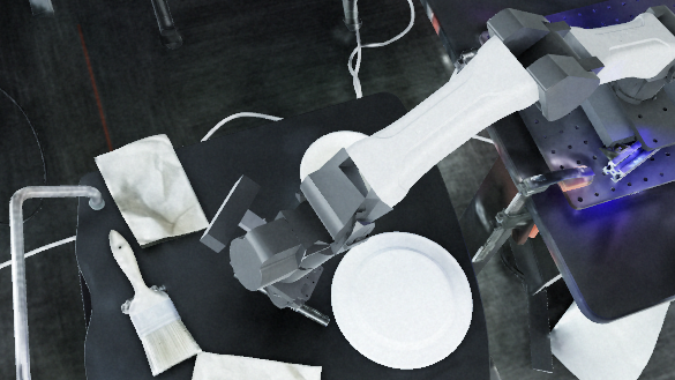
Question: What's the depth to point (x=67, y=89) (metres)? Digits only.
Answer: 1.878

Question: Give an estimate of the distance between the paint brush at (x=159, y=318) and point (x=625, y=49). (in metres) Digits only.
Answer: 0.642

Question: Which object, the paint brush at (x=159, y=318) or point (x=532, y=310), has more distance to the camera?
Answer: point (x=532, y=310)

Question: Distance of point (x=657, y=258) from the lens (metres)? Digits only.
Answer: 0.958

